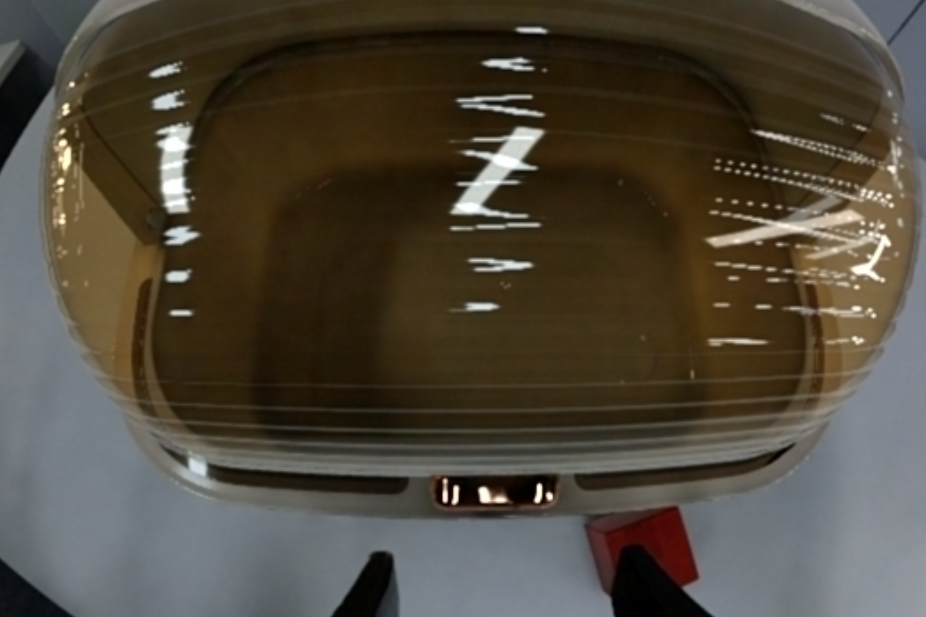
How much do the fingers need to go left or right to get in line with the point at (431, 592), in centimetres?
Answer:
3.5 cm left
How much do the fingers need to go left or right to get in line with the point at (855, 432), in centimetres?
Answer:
31.7 cm right
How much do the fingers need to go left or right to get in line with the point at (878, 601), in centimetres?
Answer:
35.2 cm right
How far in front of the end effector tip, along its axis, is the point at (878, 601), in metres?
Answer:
0.080 m
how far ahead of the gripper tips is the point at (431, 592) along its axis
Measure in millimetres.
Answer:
116 mm
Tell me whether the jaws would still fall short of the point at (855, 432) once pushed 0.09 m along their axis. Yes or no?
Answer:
Yes
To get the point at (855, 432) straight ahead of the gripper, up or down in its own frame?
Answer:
Down
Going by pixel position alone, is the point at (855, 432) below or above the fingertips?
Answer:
Above
